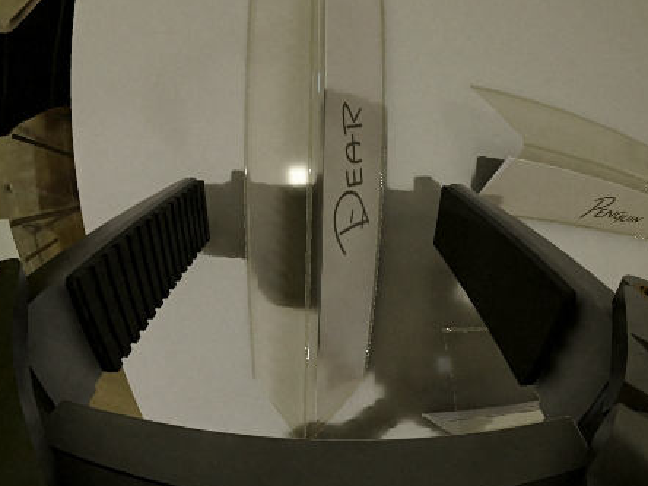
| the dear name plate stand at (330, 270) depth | 11.5 cm |
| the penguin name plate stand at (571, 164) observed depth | 9.7 cm |
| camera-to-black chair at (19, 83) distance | 68.9 cm |
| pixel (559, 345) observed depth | 4.3 cm |
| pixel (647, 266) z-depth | 15.5 cm |
